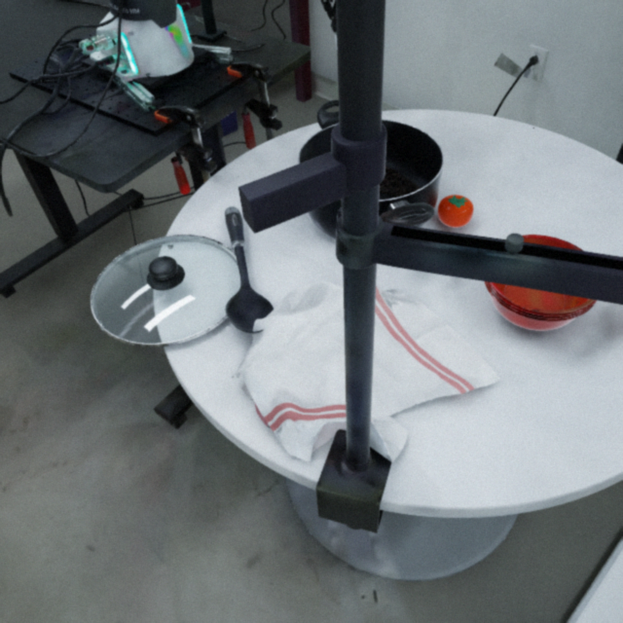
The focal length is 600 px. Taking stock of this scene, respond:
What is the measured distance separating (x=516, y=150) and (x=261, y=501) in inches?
39.44

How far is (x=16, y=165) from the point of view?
257.0cm

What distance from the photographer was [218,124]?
4.126 feet

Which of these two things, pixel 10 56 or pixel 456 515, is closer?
pixel 456 515

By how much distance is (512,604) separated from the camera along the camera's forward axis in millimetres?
1298

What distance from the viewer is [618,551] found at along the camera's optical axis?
1.320 m

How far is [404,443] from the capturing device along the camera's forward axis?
75.2 centimetres

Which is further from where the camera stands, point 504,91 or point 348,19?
point 504,91

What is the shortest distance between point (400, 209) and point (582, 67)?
1.373 m

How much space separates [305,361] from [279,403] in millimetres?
67

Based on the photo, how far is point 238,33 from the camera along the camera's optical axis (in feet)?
4.552

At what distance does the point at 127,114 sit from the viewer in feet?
3.742

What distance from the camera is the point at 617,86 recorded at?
6.058 feet

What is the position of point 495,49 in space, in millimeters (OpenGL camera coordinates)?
(639, 909, -2069)

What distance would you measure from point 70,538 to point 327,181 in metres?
1.367

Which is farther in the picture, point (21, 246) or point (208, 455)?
point (21, 246)

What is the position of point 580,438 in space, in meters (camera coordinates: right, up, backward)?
(0.339, -0.160, -0.752)

